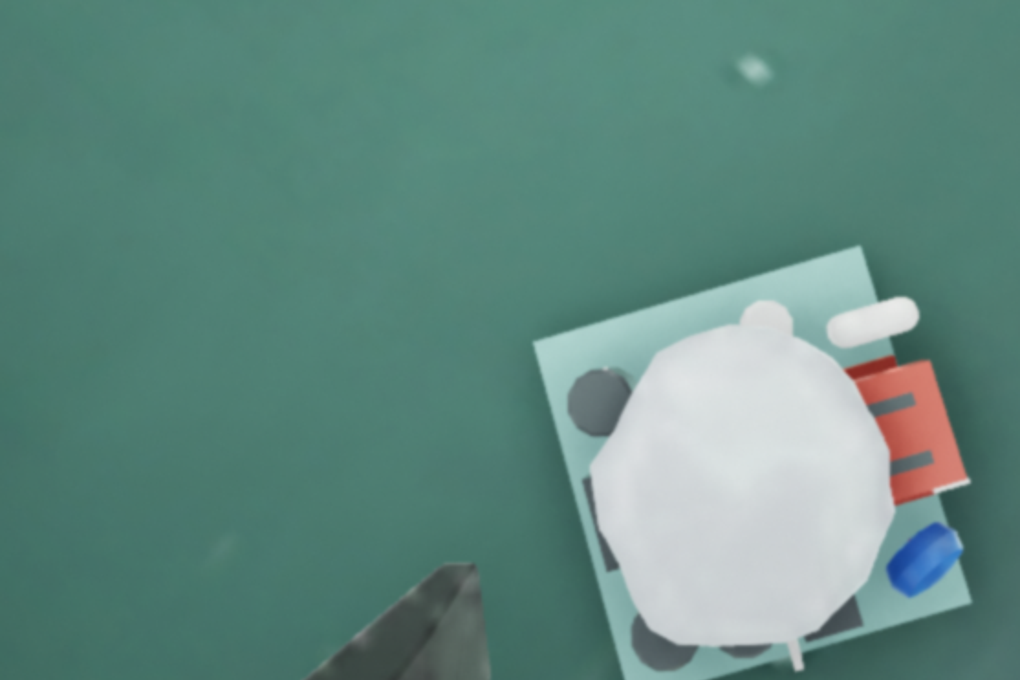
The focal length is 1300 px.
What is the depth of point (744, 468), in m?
0.141
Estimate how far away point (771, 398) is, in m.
0.143
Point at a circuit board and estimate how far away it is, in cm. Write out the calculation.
Location: (676, 415)
Edge pixels: (584, 529), (948, 422)
Span in pixels = √((948 − 584)² + (529 − 422)²) = 379 px
Real span ≈ 4.4 cm
Depth = focal length × real span ÷ span in pixels = 1300 × 4.4 ÷ 379 = 15.1 cm
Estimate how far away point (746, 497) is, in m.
0.141
